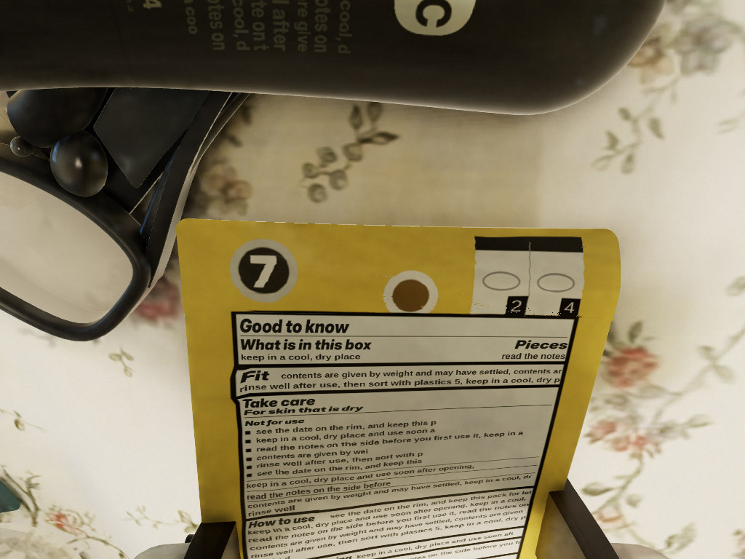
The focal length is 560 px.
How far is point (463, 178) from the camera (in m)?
0.144
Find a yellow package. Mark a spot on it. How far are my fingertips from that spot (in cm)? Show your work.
Where the fingertips would meet: at (393, 489), depth ≈ 14.9 cm
Yellow package: at (399, 436), depth ≈ 11.3 cm
Forward = object depth − fingertip depth = 11.3 − 14.9 = -3.6 cm
Right of the fingertips ≈ 0.0 cm
Down from the fingertips ≈ -2.4 cm
Distance = √(forward² + right² + down²) = √((-3.6)² + 0.0² + (-2.4)²) = 4.3 cm
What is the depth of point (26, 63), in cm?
9.3
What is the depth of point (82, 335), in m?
0.157
